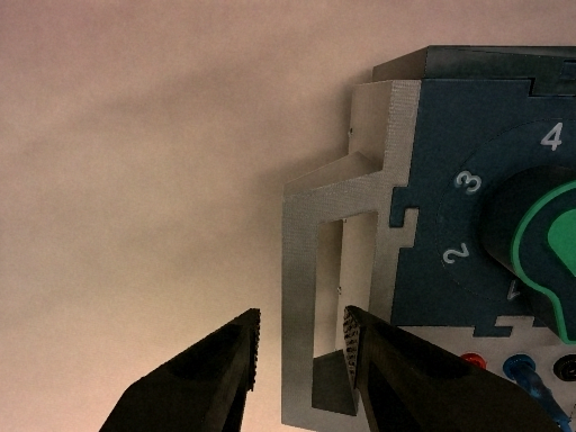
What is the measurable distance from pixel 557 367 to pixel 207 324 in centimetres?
20.2

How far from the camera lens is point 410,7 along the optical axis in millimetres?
178

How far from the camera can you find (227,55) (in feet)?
0.608

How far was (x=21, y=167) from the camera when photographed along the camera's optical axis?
0.676 feet

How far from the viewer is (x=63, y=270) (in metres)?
0.230

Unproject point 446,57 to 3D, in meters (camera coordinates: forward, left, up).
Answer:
(0.111, -0.052, 0.052)

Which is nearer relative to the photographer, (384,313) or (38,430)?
(384,313)

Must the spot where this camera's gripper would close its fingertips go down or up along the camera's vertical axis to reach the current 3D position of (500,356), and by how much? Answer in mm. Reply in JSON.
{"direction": "down", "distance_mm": 21}

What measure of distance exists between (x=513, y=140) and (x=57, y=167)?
0.236m

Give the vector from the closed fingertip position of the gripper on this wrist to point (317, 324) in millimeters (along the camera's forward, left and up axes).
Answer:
(110, -16, -36)

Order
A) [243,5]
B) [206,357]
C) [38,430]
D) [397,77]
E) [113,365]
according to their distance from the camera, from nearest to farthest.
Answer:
[206,357]
[397,77]
[243,5]
[113,365]
[38,430]

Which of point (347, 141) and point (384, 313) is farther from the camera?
point (347, 141)

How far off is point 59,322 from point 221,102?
19.6 centimetres

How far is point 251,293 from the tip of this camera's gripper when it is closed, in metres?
0.107

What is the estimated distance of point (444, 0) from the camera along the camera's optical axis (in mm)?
177

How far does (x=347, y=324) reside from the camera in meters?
0.127

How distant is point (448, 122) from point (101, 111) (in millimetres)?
182

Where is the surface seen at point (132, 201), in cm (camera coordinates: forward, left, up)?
(21.4, 9.8, 0.9)

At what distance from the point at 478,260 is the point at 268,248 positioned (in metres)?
0.125

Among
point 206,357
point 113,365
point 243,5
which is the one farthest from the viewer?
point 113,365

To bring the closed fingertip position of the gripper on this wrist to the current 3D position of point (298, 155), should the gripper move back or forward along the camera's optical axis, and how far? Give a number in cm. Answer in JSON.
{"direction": "forward", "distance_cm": 6.9}

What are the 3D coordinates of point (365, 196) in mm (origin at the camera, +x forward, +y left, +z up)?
(128, -29, 7)

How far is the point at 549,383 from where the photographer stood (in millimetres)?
159

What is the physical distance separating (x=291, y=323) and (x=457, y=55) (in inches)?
4.66

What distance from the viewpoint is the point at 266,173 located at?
20.8 centimetres

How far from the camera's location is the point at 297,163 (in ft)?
0.674

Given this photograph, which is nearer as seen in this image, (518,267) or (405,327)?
(518,267)
